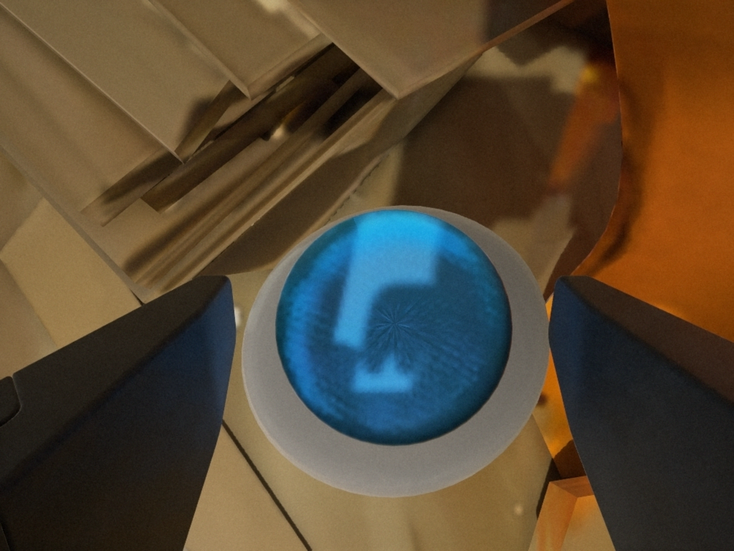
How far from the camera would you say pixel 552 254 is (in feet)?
1.046

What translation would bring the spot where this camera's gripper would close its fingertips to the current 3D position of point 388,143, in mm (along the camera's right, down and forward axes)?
(7, -67, 217)

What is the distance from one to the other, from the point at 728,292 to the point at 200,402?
21.9cm

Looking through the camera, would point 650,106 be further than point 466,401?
Yes

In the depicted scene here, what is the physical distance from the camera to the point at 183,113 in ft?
0.525

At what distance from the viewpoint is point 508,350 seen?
0.278 feet

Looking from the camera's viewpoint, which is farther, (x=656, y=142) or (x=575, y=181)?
(x=575, y=181)

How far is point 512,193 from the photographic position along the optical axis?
1.061 ft

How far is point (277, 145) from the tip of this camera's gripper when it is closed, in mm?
129

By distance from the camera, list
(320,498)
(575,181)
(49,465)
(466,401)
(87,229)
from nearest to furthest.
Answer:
(49,465) → (466,401) → (87,229) → (320,498) → (575,181)

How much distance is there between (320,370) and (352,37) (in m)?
0.087

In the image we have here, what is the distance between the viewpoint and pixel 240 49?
154 mm

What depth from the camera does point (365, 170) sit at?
0.310m

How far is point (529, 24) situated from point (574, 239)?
0.186 metres

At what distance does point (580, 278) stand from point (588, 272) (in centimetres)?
15.4

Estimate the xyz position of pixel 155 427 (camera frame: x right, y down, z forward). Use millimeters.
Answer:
(-21, 15, 65)

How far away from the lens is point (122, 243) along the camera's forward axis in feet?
0.666

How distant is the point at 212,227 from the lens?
0.219m

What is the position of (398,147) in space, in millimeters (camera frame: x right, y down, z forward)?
(16, -63, 327)

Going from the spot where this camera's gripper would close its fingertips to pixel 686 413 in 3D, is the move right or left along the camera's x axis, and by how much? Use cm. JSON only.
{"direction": "right", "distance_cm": 2.5}

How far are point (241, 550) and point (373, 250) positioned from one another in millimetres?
252

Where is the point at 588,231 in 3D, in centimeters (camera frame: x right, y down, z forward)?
(10.7, -2.1, 32.0)

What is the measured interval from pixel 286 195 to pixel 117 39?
9.7cm

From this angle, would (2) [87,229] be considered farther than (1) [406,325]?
Yes

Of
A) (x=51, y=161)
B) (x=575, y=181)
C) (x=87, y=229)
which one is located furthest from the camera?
(x=575, y=181)

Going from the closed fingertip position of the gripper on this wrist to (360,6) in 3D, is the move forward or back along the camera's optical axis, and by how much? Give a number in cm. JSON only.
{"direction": "forward", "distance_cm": 5.1}

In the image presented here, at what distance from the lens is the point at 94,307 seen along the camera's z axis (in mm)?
312
